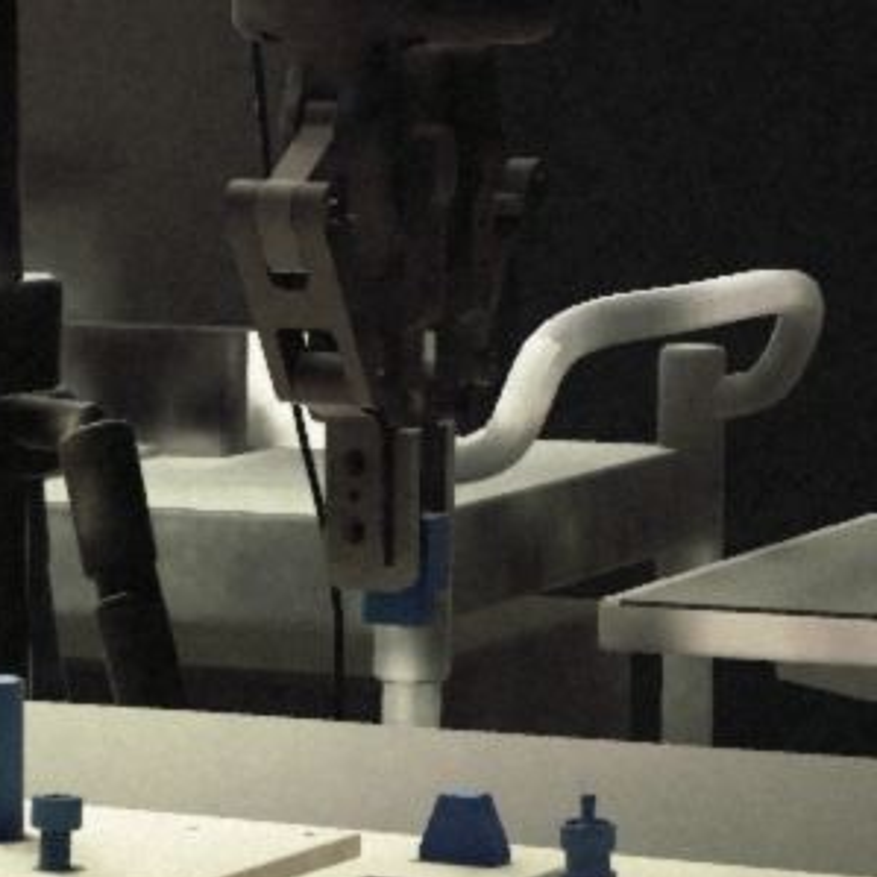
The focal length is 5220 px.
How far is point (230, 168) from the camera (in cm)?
267.4
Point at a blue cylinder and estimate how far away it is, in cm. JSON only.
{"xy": [4, 717], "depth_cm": 130.3}
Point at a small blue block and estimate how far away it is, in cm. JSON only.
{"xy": [470, 816], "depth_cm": 127.5}
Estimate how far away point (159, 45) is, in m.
2.684
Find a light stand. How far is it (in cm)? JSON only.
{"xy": [13, 318], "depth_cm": 180.1}
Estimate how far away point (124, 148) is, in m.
2.698
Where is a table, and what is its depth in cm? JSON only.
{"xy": [834, 588], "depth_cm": 271.6}
